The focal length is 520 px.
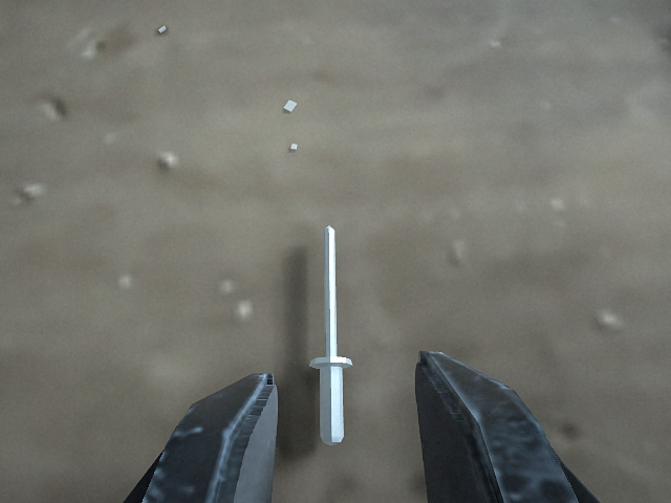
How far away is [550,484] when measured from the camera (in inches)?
1.72

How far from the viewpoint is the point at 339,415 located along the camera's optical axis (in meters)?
0.088

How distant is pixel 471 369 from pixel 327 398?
29mm

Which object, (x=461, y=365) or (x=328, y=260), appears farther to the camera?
(x=328, y=260)

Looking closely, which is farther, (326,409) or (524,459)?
(326,409)

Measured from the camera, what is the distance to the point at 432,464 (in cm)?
6.5

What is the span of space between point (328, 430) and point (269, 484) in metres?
0.018

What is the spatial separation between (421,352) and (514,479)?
0.115ft

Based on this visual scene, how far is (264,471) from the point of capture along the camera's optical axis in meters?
0.066

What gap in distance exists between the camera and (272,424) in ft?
0.243

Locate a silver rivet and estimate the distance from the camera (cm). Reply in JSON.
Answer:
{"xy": [328, 373], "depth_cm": 9.0}

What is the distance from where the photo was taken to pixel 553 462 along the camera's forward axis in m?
0.046

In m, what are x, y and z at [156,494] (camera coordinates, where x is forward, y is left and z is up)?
(0.046, 0.016, -0.022)

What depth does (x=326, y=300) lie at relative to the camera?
96mm

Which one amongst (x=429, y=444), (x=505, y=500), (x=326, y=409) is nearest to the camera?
(x=505, y=500)

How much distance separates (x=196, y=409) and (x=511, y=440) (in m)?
0.036

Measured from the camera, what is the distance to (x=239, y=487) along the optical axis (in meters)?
0.049

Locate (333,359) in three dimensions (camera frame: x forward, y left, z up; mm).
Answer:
(89, 0, -19)
